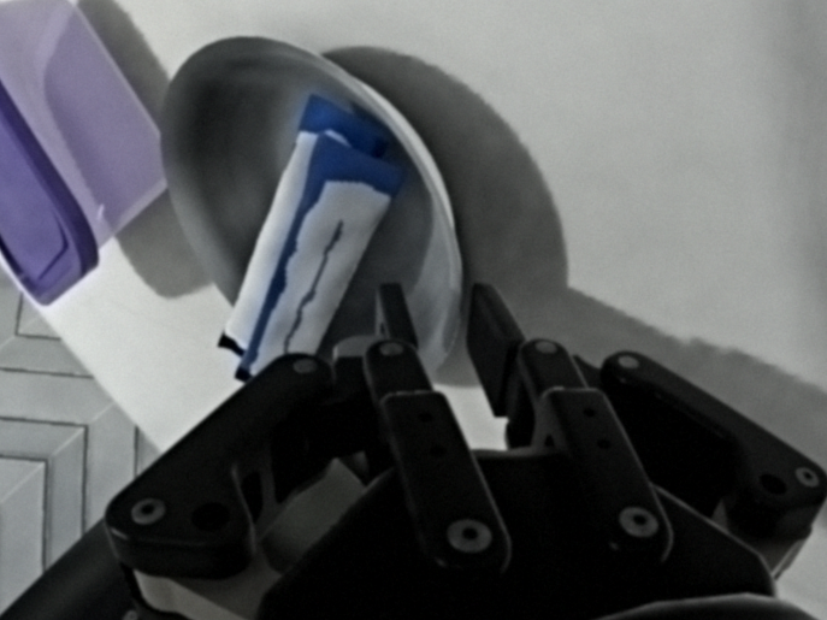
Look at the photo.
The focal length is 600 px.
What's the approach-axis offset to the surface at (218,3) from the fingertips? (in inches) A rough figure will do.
3 in
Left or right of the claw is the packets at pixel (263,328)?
Left
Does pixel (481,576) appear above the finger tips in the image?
No
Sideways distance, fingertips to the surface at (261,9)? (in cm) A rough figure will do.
5 cm to the left
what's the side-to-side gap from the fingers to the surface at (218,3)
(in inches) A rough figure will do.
3 in to the left
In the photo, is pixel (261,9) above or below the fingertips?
Above
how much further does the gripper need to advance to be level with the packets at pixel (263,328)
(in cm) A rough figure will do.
4 cm
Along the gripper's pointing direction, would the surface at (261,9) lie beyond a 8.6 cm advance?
No
